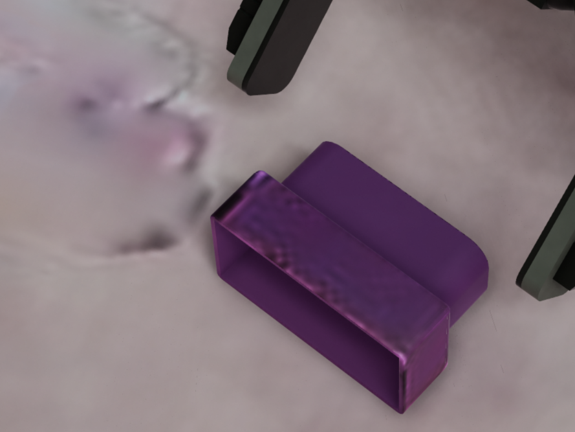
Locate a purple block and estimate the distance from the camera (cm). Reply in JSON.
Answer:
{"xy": [346, 279], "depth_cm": 58.0}

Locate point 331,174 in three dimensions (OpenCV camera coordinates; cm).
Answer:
(1.1, -1.0, 60.0)

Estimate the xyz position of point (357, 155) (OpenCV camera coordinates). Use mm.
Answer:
(19, -16, 636)

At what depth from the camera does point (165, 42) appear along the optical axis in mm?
658

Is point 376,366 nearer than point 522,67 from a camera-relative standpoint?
Yes

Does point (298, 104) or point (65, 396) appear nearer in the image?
point (65, 396)

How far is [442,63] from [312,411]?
0.112 meters

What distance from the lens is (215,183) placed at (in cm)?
63.4

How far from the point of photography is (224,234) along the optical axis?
1.976 feet

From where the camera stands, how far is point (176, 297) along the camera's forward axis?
61.6cm

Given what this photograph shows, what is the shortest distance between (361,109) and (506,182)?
45mm

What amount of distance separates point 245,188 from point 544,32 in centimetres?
11.1

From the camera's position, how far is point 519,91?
0.645 metres

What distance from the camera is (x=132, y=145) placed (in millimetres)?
641

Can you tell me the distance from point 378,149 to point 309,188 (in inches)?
1.76

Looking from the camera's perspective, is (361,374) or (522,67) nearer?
(361,374)

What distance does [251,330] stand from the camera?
61.0 cm

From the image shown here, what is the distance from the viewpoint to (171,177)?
635 millimetres
